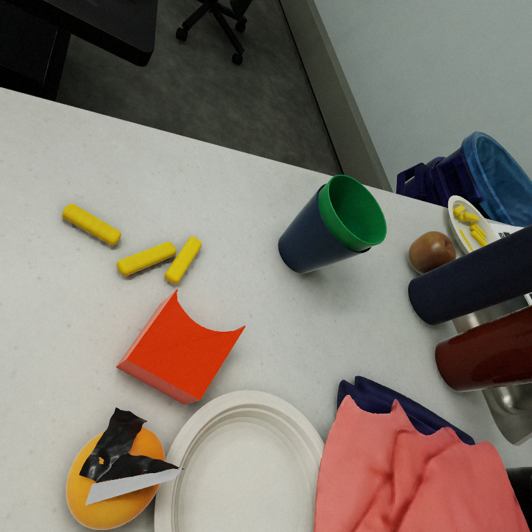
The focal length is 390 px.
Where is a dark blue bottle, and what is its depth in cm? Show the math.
Location: (506, 275)
Opposite edges: (466, 254), (490, 306)
Size in the image = √((490 - 466)² + (306 - 254)²) = 57 px
Physical size ≈ 7.1 cm
Depth = focal length × physical size / size in the image = 390 × 7.1 / 57 = 48.6 cm
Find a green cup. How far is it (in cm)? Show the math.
Location: (350, 215)
Opposite edges: (324, 186), (380, 243)
Size in the image = √((380 - 324)² + (243 - 186)²) = 80 px
Physical size ≈ 7.8 cm
Depth = focal length × physical size / size in the image = 390 × 7.8 / 80 = 38.0 cm
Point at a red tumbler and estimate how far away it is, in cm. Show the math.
Location: (488, 360)
Opposite edges: (482, 324), (491, 388)
Size in the image = √((491 - 482)² + (388 - 324)²) = 65 px
Physical size ≈ 7.9 cm
Depth = focal length × physical size / size in the image = 390 × 7.9 / 65 = 47.4 cm
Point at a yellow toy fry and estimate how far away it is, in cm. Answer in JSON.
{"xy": [183, 266], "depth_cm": 33.6}
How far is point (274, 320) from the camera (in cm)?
38.5
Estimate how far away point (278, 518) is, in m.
0.299
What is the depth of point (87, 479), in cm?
21.3
